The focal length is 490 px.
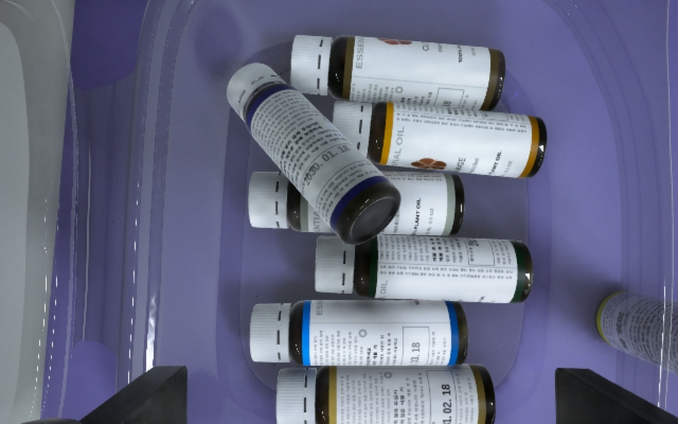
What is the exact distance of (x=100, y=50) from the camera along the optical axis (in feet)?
0.663

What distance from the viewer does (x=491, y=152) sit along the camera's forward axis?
176 mm

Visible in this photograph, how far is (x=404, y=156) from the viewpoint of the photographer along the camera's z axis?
17.9cm

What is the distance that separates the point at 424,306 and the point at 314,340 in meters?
0.042

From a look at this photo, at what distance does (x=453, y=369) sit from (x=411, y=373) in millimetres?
16

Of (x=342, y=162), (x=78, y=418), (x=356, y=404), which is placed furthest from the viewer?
(x=78, y=418)

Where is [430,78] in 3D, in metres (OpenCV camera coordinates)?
(0.033, -0.048, 0.177)

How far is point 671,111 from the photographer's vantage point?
202 mm

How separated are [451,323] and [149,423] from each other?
0.368 feet

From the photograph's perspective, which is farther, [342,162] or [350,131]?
[350,131]

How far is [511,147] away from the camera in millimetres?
175

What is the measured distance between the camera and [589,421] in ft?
0.320

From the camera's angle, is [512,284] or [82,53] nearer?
[512,284]

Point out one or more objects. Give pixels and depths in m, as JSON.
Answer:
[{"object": "small bottle", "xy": [422, 329], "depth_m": 0.173}]

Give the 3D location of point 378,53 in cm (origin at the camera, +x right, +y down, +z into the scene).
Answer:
(1.4, -5.7, 17.6)

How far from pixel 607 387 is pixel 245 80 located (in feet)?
0.474

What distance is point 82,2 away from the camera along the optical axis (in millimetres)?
203

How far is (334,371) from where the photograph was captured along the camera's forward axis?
179 millimetres
